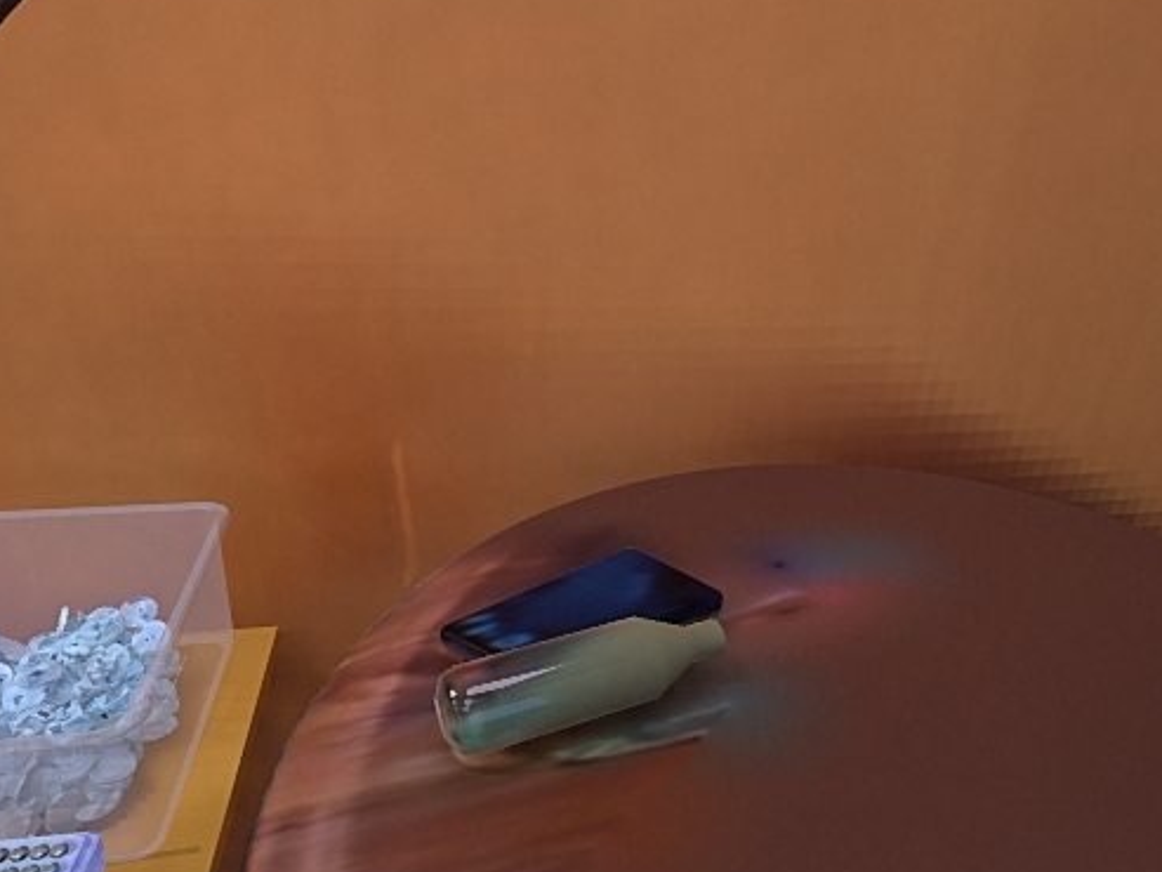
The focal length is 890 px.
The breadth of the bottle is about 2 inches.
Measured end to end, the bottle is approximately 7 inches.
